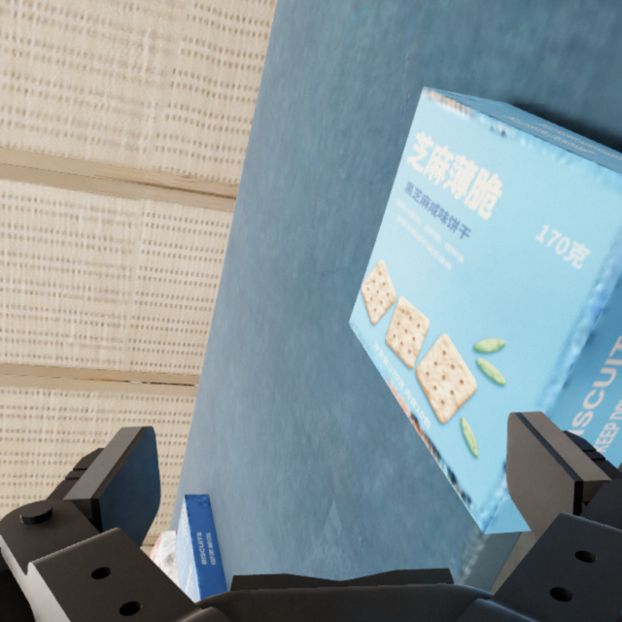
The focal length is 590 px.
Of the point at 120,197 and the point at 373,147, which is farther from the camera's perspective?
the point at 120,197

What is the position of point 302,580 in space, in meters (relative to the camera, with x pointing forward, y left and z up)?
(0.084, 0.001, -0.038)

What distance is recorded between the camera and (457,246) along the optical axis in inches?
10.22

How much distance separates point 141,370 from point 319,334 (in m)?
0.998

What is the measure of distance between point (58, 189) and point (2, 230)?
0.144 metres

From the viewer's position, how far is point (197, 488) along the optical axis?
3.173 ft

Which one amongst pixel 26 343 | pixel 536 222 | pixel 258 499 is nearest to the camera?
pixel 536 222

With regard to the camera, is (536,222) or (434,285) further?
(434,285)

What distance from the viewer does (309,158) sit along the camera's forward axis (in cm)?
60.8

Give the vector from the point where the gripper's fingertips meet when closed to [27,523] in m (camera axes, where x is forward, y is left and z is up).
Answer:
(-0.054, 0.052, -0.001)

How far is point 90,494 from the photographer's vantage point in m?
0.109

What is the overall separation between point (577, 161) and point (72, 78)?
3.709 feet

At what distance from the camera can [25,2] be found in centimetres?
105.6

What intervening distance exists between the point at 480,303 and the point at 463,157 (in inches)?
2.69

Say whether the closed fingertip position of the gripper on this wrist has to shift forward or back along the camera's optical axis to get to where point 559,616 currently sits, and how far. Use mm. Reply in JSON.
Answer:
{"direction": "back", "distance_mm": 86}

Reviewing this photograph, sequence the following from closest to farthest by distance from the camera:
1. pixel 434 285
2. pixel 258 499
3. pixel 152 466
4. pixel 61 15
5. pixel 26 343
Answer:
pixel 152 466 → pixel 434 285 → pixel 258 499 → pixel 61 15 → pixel 26 343

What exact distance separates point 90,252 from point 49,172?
18.3cm

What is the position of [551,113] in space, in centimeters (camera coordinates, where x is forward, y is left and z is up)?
(28.3, -11.5, 9.4)

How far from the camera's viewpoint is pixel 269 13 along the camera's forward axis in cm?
118.0

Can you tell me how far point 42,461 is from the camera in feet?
4.754

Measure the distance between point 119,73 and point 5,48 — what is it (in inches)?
7.72

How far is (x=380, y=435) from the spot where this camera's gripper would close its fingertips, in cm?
26.7

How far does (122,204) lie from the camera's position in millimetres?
1221

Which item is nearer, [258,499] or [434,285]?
[434,285]

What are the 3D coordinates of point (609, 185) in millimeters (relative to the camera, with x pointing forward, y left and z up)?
(185, -93, 39)

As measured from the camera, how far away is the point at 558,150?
0.682 ft

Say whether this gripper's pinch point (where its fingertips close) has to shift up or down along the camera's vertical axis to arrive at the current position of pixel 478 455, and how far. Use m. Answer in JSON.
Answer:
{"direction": "down", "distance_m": 0.022}
